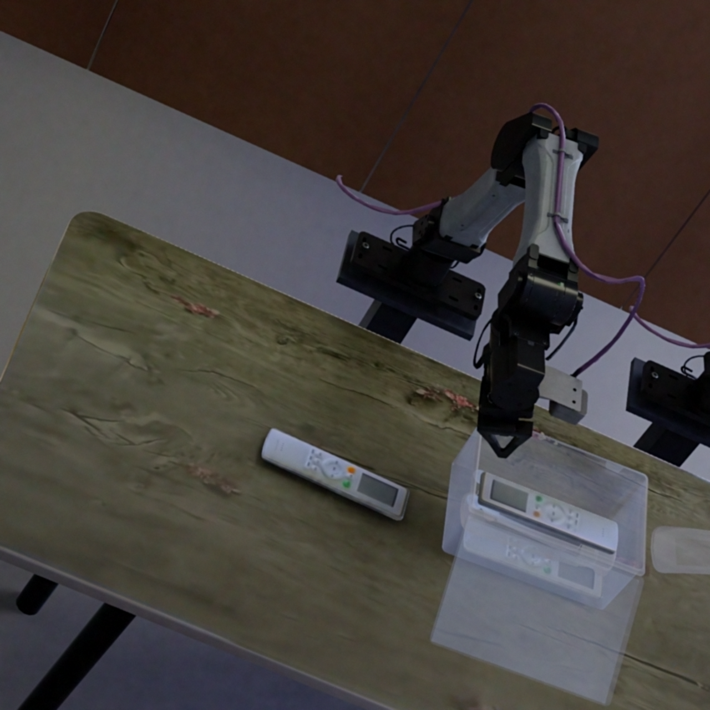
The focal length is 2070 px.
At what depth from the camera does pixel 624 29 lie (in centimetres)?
384.2

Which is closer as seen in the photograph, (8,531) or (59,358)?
(8,531)

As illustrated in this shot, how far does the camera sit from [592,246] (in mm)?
4212

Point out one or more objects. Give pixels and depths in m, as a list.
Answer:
- large clear silicone cover (670,561): 2.615 m
- large white remote (520,502): 2.674 m

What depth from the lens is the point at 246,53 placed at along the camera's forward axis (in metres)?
4.029

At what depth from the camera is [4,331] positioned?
11.814 ft

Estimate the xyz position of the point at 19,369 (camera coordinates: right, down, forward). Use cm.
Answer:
(-41.7, 1.8, 257.3)

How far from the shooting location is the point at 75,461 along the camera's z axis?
2.516 metres

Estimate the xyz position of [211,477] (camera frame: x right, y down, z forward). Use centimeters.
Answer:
(-18.0, 15.3, 258.6)

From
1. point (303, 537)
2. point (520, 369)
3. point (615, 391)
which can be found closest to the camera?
point (520, 369)

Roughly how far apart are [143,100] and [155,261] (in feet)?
4.614

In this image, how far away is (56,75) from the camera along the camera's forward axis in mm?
4077

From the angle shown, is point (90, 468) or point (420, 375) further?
point (420, 375)

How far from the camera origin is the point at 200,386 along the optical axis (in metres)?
2.676

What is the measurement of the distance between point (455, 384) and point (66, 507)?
645 mm

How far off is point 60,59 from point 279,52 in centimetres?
44.9

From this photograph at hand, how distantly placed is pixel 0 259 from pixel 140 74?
1.956 feet

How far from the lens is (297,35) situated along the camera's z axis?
397.9 cm
